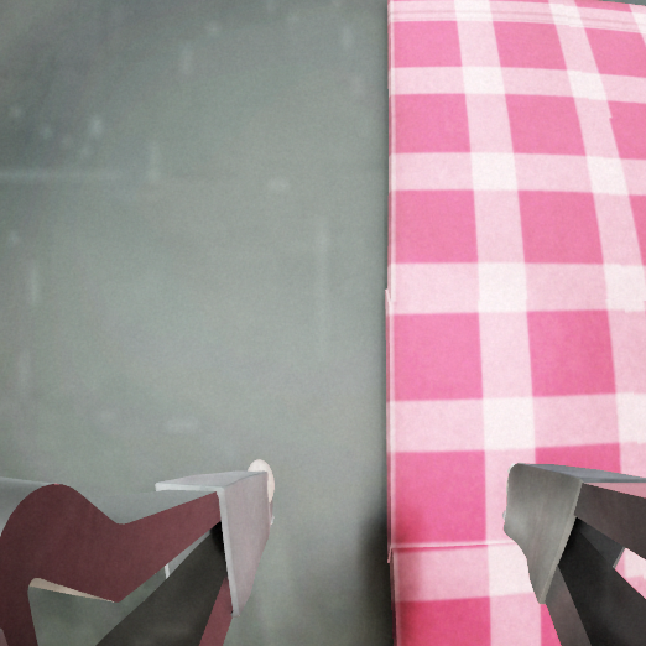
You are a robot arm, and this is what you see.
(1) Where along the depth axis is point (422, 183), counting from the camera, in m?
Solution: About 0.168 metres.
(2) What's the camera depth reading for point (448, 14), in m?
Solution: I'd estimate 0.189 metres.
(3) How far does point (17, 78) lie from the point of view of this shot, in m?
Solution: About 0.234 metres.
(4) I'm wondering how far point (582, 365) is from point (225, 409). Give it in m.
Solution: roughly 0.109 metres
